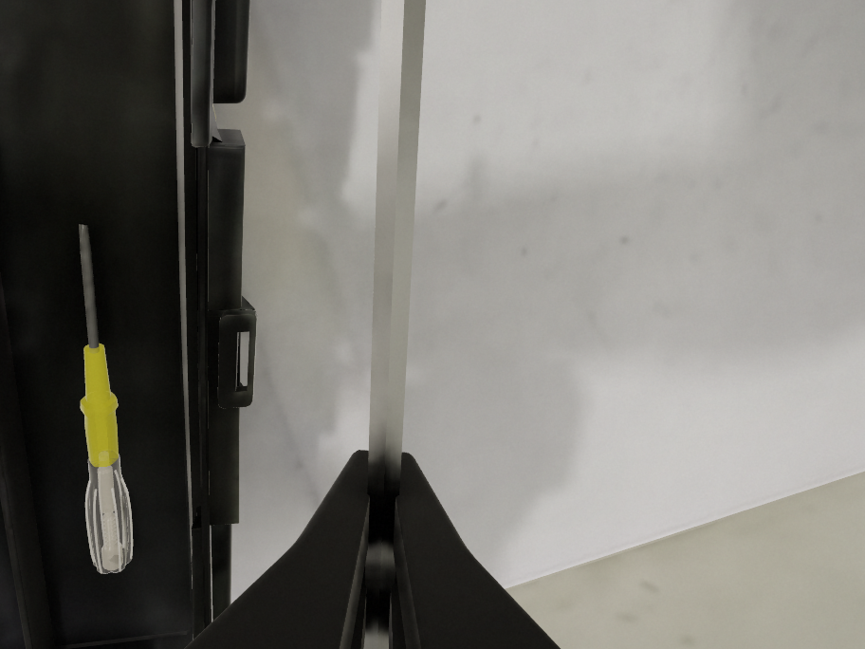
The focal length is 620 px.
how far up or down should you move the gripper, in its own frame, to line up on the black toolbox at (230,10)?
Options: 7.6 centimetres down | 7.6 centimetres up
7.6 centimetres up
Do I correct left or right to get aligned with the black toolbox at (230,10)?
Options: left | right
left
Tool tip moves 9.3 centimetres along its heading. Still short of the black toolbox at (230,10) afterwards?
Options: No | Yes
No
